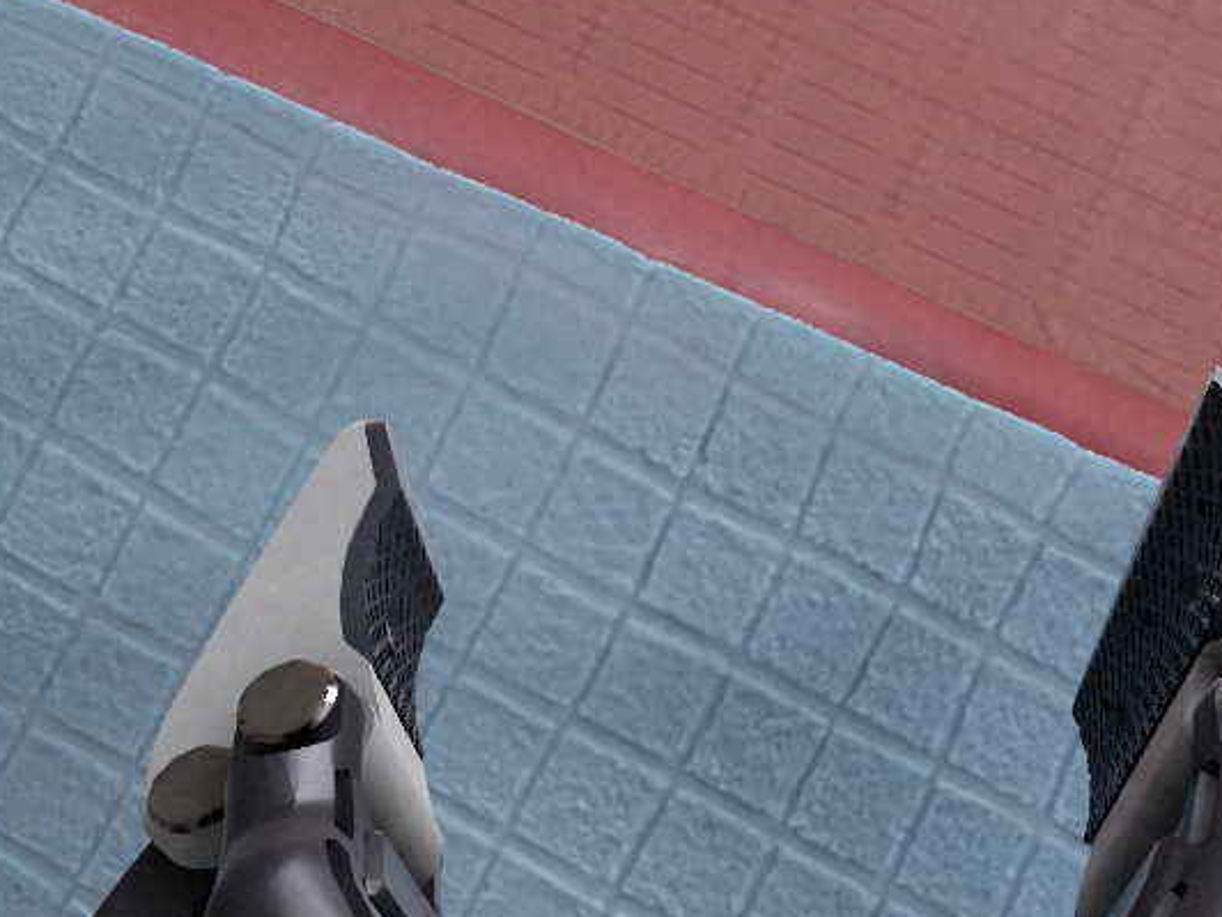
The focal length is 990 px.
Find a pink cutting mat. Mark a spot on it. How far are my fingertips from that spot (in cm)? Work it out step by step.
Where the fingertips would meet: at (777, 416), depth ≈ 13.1 cm
Pink cutting mat: at (511, 166), depth ≈ 28.4 cm
Forward = object depth − fingertip depth = 28.4 − 13.1 = 15.3 cm
Right of the fingertips ≈ -7.1 cm
Down from the fingertips ≈ -8.2 cm
Straight-line distance = √(forward² + right² + down²) = √(15.3² + (-7.1)² + (-8.2)²) = 18.8 cm
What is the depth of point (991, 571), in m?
0.271
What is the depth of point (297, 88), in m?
0.286
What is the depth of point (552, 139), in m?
0.284
